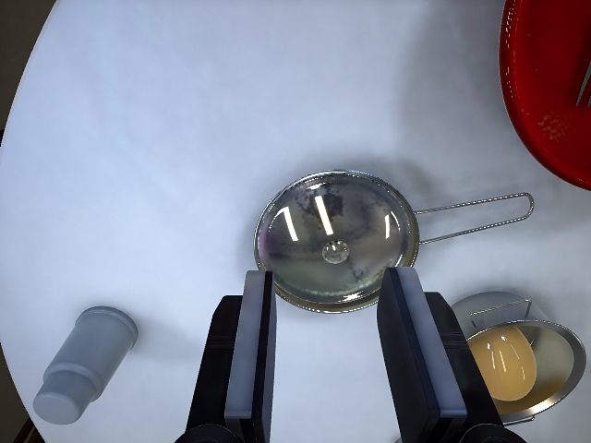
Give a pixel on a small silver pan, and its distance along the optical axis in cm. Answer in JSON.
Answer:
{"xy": [416, 239], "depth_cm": 22.2}

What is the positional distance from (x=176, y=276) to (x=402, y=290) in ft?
0.705

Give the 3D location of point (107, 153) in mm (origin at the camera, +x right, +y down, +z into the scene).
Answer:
(-115, -41, 227)

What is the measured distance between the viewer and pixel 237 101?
21.3cm

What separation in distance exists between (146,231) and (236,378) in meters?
0.205

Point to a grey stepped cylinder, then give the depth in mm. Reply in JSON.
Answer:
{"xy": [68, 374], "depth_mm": 231}

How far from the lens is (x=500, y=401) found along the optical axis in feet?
0.928

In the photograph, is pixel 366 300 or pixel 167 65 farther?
pixel 366 300

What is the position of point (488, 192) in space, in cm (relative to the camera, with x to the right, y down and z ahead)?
(12.4, -1.9, 23.8)

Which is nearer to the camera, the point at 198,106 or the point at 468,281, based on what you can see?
the point at 198,106

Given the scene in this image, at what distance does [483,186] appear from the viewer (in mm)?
236

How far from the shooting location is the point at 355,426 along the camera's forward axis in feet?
1.117

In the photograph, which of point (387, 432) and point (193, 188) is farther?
point (387, 432)

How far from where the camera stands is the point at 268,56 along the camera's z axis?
0.203 metres

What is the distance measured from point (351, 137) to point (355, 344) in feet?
0.544

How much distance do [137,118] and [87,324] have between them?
15.1 cm

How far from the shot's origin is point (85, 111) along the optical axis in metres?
0.216

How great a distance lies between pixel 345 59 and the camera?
20.3 cm

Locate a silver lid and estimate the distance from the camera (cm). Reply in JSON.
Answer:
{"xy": [326, 220], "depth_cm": 20.8}

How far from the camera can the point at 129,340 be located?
27.8 centimetres
